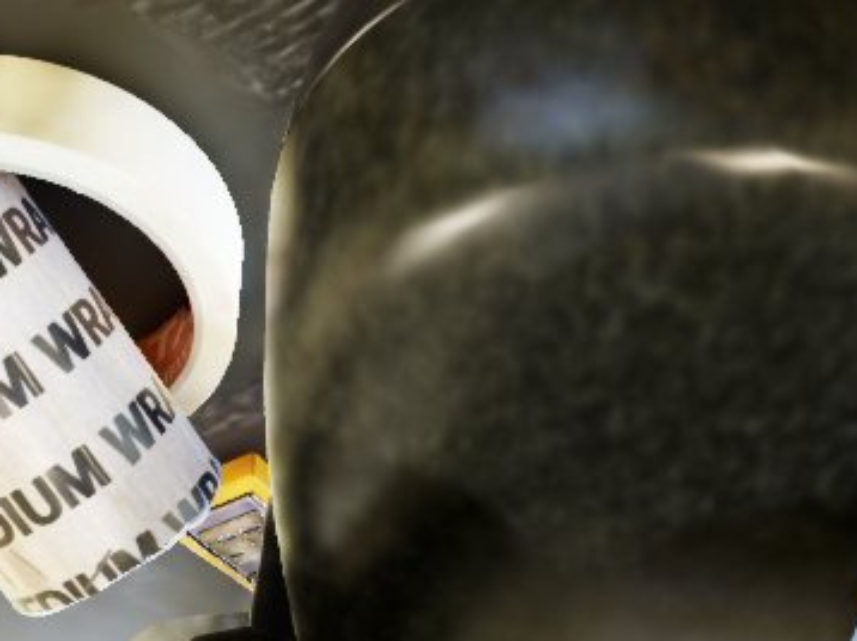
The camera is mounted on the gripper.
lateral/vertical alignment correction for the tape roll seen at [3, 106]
9.3 centimetres to the left and 4.1 centimetres up in the end effector's frame.
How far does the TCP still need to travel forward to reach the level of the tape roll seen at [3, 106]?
10.3 centimetres or so.
